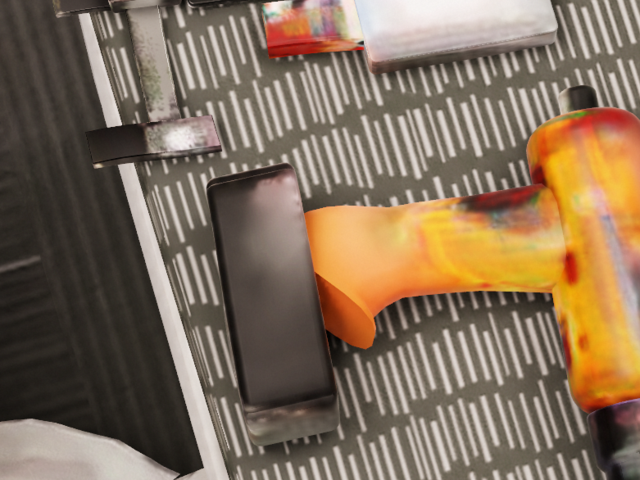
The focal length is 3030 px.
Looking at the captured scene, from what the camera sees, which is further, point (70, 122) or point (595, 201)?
point (70, 122)

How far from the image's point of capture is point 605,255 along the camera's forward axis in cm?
131.8

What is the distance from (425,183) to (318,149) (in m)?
0.052

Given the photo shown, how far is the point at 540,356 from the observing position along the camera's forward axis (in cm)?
136.4

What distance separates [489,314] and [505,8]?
14.1cm

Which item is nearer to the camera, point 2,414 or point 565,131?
point 565,131

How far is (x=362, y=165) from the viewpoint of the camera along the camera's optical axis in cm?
138.8

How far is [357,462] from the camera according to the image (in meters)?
1.354

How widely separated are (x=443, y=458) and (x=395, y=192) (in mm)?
125

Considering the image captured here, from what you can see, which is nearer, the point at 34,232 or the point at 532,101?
the point at 532,101

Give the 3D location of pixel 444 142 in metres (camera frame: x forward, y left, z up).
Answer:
(1.389, -0.057, 0.045)

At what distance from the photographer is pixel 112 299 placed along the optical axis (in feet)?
6.437

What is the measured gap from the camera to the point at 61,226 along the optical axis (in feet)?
6.479

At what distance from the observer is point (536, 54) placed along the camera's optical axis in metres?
1.399

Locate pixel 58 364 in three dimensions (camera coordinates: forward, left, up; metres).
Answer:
(1.950, 0.168, -0.080)

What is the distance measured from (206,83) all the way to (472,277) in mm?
164

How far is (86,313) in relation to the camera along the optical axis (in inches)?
77.14
